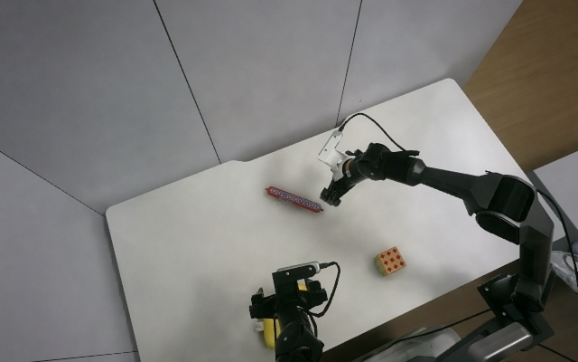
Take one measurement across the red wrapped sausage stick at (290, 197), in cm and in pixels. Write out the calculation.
Real size ≈ 17.9 cm
Edge pixels: (265, 188), (323, 210)
Apparent size = √((323 - 265)² + (210 - 188)²) = 62 px
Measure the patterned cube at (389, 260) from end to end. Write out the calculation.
Real size ≈ 7.0 cm
Edge pixels: (378, 267), (400, 255)
Apparent size = √((400 - 378)² + (267 - 255)²) = 25 px
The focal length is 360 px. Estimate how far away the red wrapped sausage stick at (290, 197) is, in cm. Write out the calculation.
Distance from the camera = focal length × real size / apparent size = 360 × 17.9 / 62 = 103.9 cm
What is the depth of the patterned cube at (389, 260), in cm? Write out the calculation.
Distance from the camera = focal length × real size / apparent size = 360 × 7.0 / 25 = 100.8 cm
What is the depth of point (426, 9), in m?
0.878
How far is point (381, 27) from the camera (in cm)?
86.9
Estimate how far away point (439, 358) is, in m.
0.864
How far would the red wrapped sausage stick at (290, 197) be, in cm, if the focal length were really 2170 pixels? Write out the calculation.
Distance from the camera = focal length × real size / apparent size = 2170 × 17.9 / 62 = 626.5 cm
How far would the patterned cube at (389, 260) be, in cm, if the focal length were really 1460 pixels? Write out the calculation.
Distance from the camera = focal length × real size / apparent size = 1460 × 7.0 / 25 = 408.8 cm
